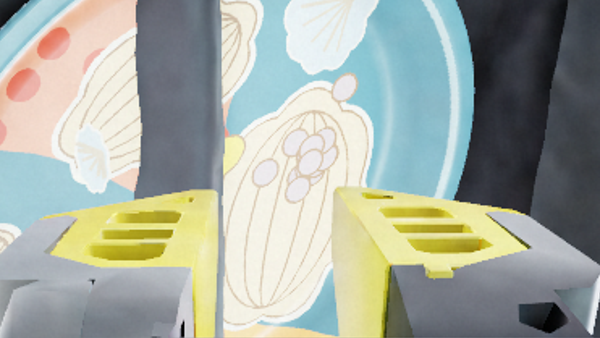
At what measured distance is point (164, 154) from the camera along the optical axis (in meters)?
0.31

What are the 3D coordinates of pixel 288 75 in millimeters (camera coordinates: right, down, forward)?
(-3, -26, 324)

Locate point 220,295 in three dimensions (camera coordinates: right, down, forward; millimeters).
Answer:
(-24, 39, 349)

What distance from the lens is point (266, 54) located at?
31.5 cm

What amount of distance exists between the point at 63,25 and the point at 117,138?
0.128 feet

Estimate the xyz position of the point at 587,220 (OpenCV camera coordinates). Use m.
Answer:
(0.083, 0.015, 0.338)

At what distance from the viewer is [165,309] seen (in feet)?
0.40

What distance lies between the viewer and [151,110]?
0.30 metres

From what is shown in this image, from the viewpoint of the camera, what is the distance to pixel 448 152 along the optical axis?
359 mm

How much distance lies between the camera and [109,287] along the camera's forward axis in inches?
5.04

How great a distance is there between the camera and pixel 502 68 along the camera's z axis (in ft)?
1.16

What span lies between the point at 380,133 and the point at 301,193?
0.03 metres

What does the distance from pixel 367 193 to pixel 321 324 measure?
191 millimetres

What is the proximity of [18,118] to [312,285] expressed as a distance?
5.17 inches

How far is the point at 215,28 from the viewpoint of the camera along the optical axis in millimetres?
297

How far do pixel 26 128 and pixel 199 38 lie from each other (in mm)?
50

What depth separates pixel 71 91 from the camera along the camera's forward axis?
0.28m
